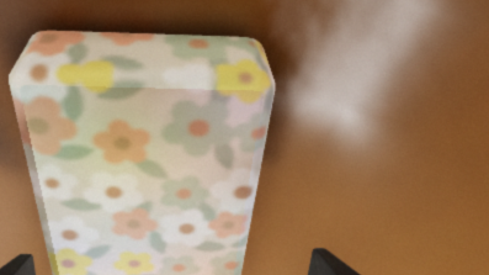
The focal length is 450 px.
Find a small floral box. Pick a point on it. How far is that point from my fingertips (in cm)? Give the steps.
Where the fingertips would meet: pixel (174, 269), depth ≈ 11.2 cm
Small floral box: pixel (133, 200), depth ≈ 10.6 cm
Forward = object depth − fingertip depth = 10.6 − 11.2 = -0.6 cm
Right of the fingertips ≈ -0.9 cm
Down from the fingertips ≈ -1.8 cm
Straight-line distance = √(forward² + right² + down²) = √((-0.6)² + (-0.9)² + (-1.8)²) = 2.1 cm
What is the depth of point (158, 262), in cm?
12.1
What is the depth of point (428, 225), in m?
0.150
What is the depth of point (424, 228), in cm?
15.1
